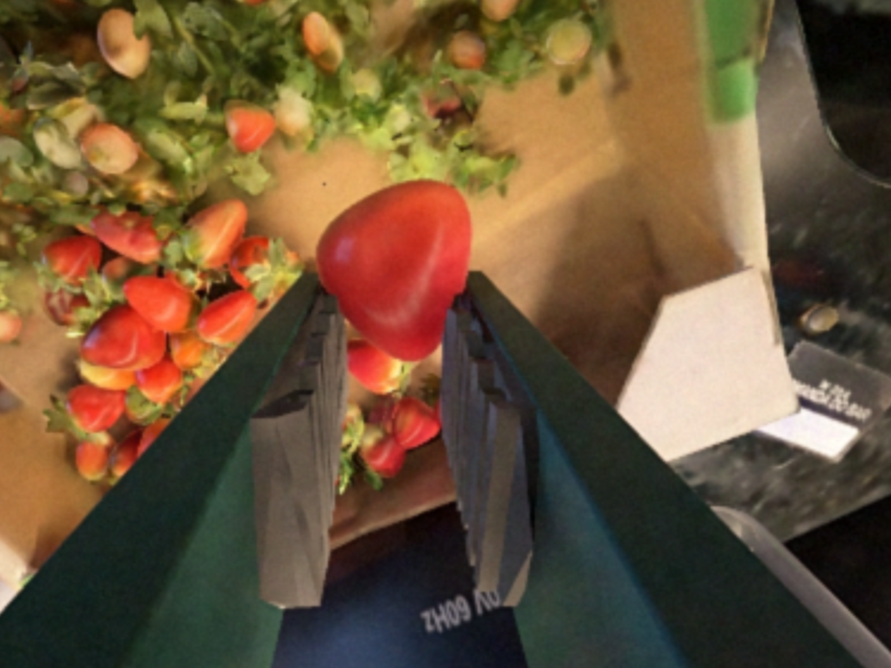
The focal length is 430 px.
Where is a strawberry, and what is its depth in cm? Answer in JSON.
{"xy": [167, 312], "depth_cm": 18.4}
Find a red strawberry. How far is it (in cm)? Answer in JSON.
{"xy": [400, 255], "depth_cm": 5.8}
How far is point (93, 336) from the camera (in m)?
0.181
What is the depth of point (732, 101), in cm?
12.3
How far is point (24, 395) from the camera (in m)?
0.224
